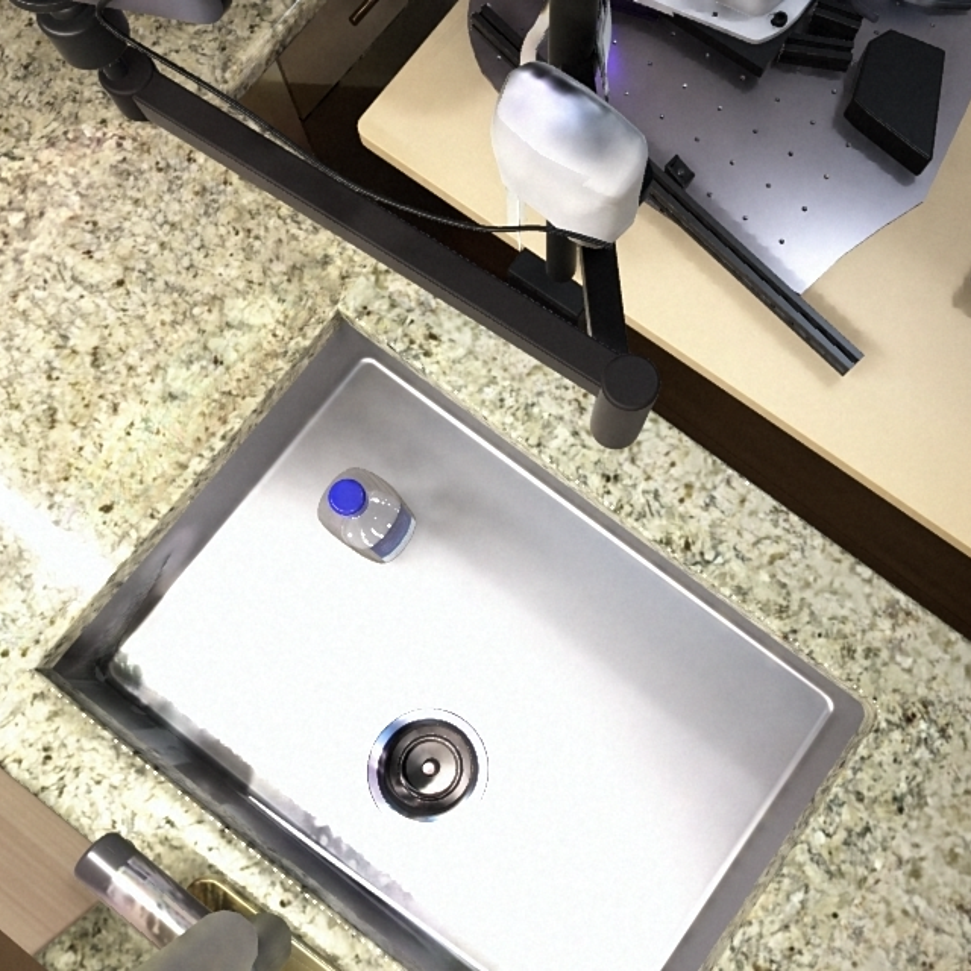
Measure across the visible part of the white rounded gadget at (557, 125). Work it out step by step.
Real size ≈ 6.8 cm
Edge pixels: (491, 139), (618, 113)
Size in the image = √((618 - 491)² + (139 - 113)²) = 130 px
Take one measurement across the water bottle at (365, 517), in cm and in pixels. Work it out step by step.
Real size ≈ 6.3 cm
Edge pixels: (346, 544), (390, 485)
Size in the image = √((390 - 346)² + (544 - 485)²) = 74 px
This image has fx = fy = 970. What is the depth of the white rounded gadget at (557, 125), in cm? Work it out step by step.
Depth = focal length × real size / size in the image = 970 × 6.8 / 130 = 50.7 cm
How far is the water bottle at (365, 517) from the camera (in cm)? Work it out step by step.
Depth = focal length × real size / size in the image = 970 × 6.3 / 74 = 82.6 cm
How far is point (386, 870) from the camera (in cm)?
90.5
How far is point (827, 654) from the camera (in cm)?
78.8
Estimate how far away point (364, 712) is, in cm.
93.4
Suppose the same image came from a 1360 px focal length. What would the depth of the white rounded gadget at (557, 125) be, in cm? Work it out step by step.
Depth = focal length × real size / size in the image = 1360 × 6.8 / 130 = 71.1 cm
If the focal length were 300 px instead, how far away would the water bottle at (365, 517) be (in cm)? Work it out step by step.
Depth = focal length × real size / size in the image = 300 × 6.3 / 74 = 25.5 cm
